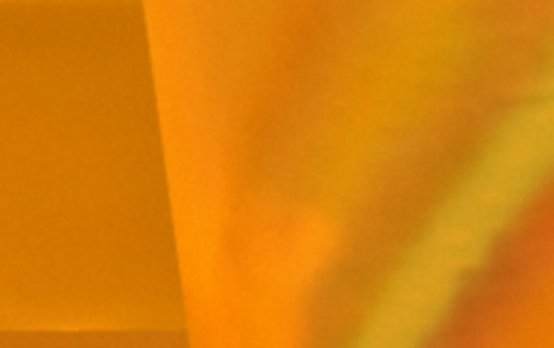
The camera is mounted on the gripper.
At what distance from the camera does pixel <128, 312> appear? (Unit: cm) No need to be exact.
Looking through the camera, pixel <128, 312> is about 15 centimetres away.

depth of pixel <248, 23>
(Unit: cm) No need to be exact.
Pixel <248, 23> sits 8 centimetres from the camera.

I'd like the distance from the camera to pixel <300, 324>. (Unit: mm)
From the lens, pixel <300, 324> is about 90 millimetres away.

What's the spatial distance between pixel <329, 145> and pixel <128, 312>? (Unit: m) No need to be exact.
A straight line from pixel <329, 145> to pixel <128, 312> would be 0.08 metres long.

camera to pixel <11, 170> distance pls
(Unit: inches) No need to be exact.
Seen from the camera, pixel <11, 170> lies at a depth of 6 inches.

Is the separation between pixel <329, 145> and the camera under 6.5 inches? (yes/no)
Yes

